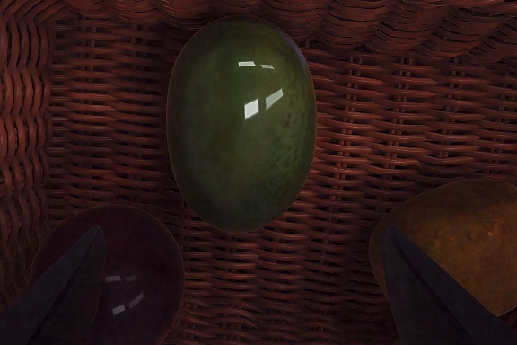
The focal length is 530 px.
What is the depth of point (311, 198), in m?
0.243
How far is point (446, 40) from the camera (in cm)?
20.6
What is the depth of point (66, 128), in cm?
23.8
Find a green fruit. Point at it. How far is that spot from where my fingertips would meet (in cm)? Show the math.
Where the fingertips would meet: pixel (243, 243), depth ≈ 15.3 cm
Green fruit: pixel (239, 100), depth ≈ 17.7 cm
Ahead = object depth - fingertip depth = 17.7 - 15.3 = 2.4 cm
Right of the fingertips ≈ -0.1 cm
Down from the fingertips ≈ -4.3 cm
Straight-line distance = sqrt(ahead^2 + right^2 + down^2) = sqrt(2.4^2 + (-0.1)^2 + (-4.3)^2) = 4.9 cm
